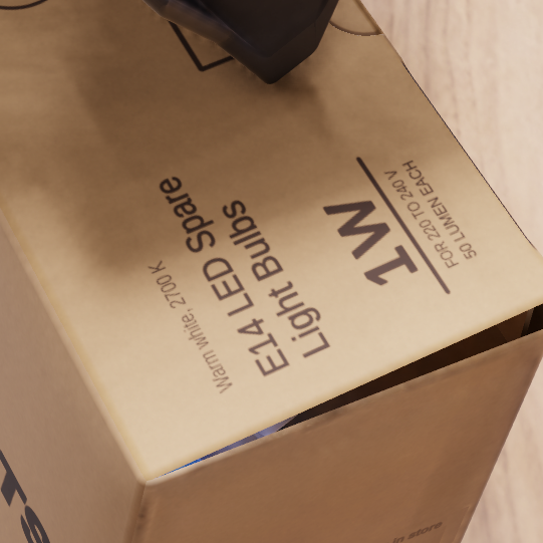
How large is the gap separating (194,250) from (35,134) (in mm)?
40

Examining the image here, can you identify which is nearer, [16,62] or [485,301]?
[485,301]

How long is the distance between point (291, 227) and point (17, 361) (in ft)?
0.192

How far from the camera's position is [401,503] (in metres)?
0.436

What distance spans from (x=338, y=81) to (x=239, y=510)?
8.7 cm

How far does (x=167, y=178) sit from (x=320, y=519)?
7.3cm

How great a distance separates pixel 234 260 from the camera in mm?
401

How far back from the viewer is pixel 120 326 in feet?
1.288

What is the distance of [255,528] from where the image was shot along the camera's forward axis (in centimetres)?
41.1

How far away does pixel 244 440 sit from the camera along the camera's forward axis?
497 millimetres

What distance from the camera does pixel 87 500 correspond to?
0.401 m

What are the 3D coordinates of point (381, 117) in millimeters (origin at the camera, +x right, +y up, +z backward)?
(21, 30, -422)

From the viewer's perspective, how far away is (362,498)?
1.394 ft

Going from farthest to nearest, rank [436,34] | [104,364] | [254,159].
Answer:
[436,34] → [254,159] → [104,364]

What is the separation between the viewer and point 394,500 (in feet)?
1.422

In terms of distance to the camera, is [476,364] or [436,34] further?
[436,34]

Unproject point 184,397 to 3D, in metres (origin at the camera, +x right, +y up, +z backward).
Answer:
(-0.015, -0.022, -0.385)

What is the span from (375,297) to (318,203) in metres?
0.023

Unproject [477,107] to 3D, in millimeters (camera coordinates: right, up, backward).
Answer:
(62, 49, -661)

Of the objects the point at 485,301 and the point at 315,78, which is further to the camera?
the point at 315,78

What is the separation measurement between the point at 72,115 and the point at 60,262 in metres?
0.034

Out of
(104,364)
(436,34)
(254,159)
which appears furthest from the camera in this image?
(436,34)

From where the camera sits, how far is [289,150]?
416 millimetres
